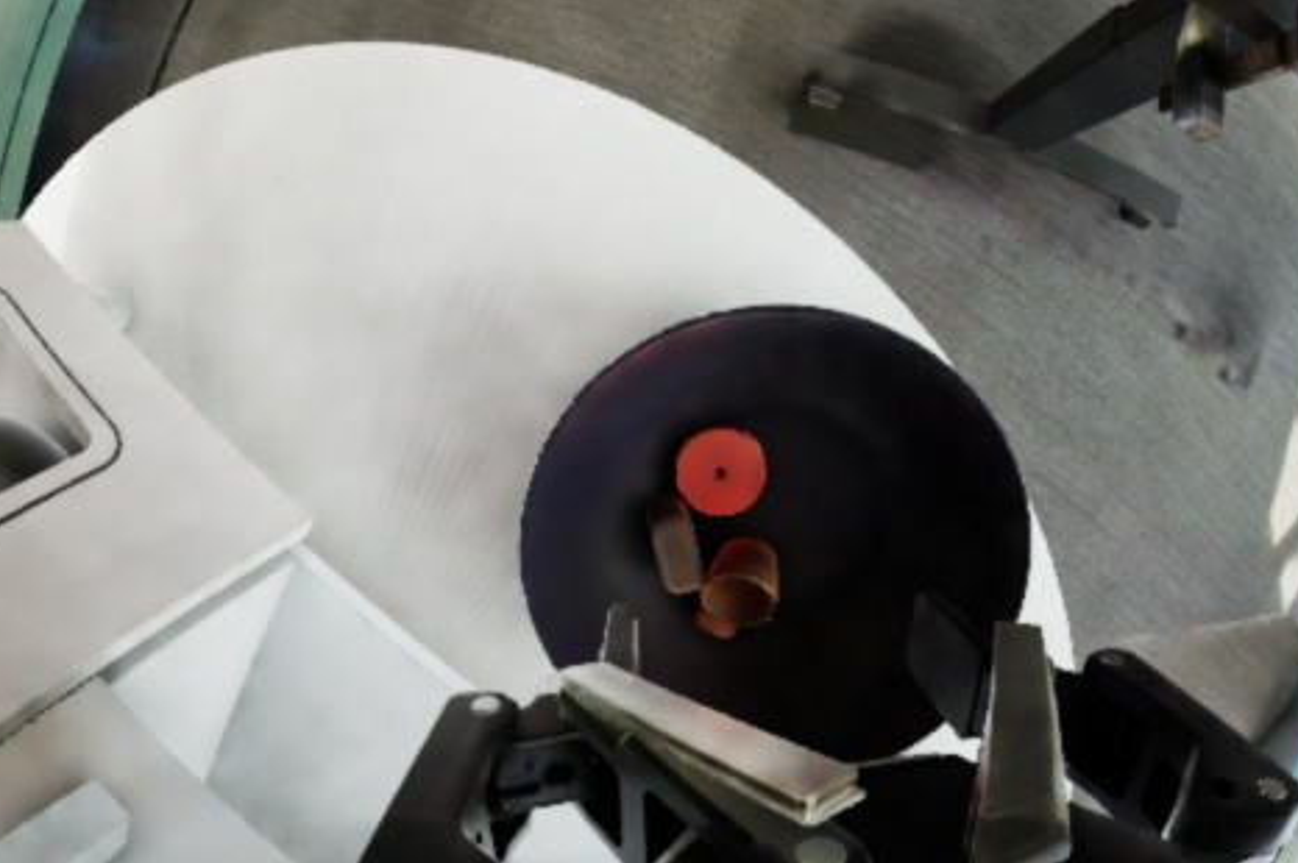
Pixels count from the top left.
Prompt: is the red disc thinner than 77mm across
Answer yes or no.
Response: yes

